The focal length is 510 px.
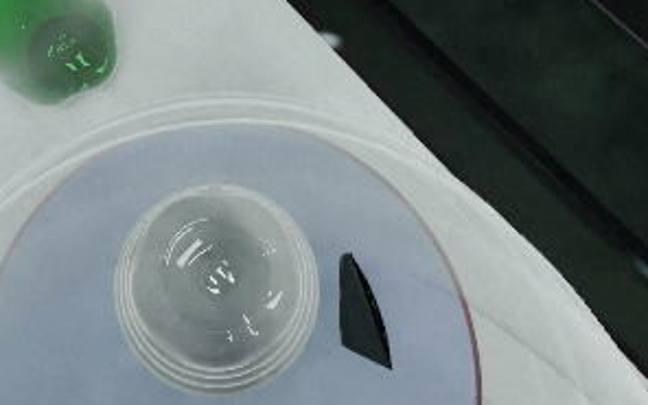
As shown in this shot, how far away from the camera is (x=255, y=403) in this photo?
151 millimetres

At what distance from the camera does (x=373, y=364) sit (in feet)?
0.369

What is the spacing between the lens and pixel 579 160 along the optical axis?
9.32 inches

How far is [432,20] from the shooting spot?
0.228 metres

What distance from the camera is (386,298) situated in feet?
0.347

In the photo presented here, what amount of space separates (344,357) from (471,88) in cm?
14.9

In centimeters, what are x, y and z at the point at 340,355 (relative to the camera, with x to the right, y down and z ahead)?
(0.1, 3.5, 13.3)

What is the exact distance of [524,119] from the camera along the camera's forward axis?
0.234 meters

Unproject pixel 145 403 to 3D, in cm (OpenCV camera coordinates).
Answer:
(-4.6, 5.0, 13.1)

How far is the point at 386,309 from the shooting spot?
107 millimetres

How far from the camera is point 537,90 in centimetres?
23.5

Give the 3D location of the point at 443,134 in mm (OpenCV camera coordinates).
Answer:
(49, -32, 241)

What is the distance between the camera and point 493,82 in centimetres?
23.2
